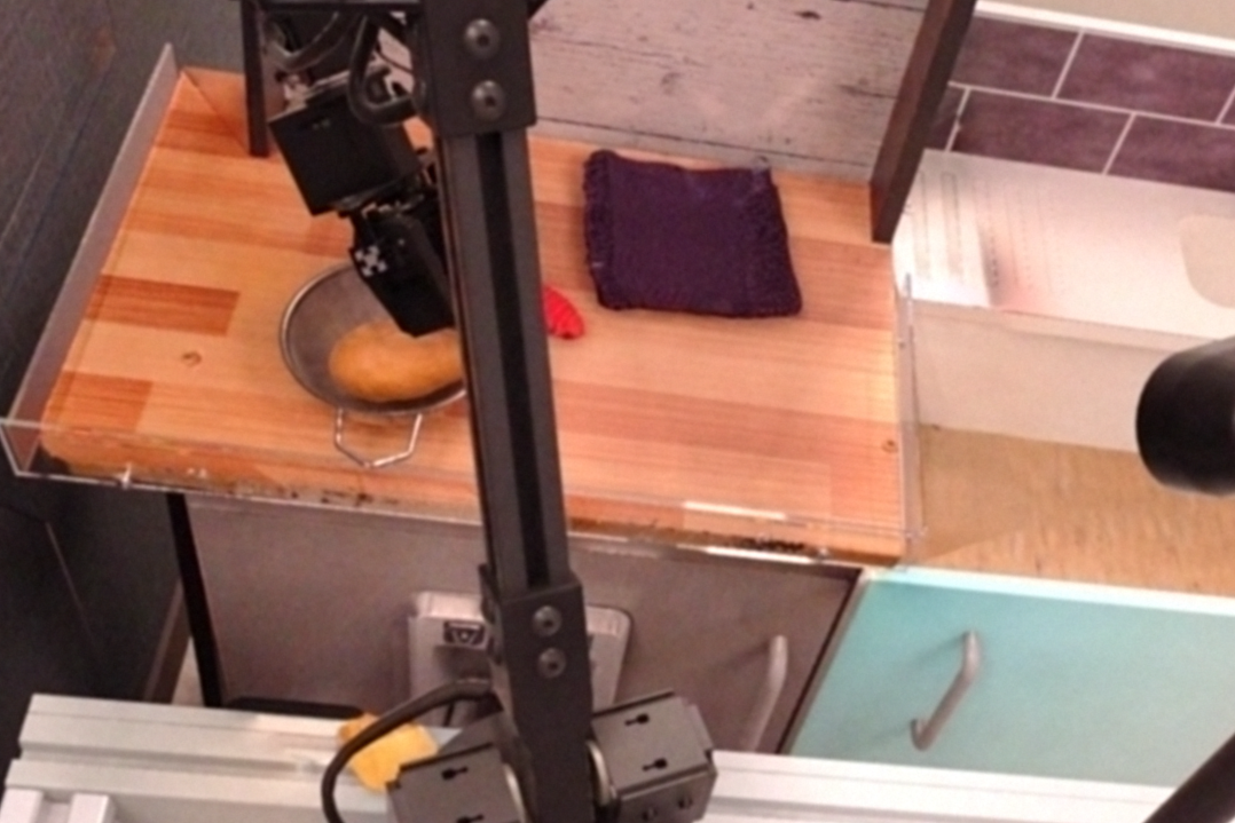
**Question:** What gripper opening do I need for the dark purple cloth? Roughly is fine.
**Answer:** 11 cm.

